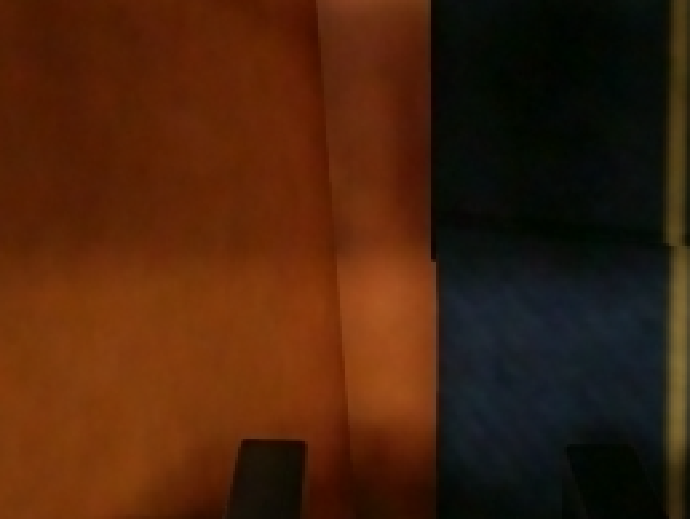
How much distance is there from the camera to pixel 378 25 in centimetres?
17.3

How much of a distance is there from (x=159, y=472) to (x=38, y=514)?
0.061 feet

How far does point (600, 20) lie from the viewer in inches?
6.06

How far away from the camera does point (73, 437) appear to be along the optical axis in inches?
5.34

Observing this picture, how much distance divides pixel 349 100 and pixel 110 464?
57 millimetres

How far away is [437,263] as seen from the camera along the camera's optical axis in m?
0.170

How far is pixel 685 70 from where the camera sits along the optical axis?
5.90 inches

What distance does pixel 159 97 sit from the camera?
0.481 feet

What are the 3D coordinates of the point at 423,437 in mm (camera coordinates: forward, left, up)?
(181, -10, -22)

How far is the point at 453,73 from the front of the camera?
0.540 ft

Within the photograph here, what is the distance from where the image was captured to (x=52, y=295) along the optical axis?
13.3 cm

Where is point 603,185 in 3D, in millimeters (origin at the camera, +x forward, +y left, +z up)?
(157, -27, 8)

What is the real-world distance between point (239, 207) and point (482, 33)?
0.107 feet

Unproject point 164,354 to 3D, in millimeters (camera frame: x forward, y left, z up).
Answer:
(149, 18, -9)

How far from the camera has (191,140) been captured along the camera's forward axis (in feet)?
0.499
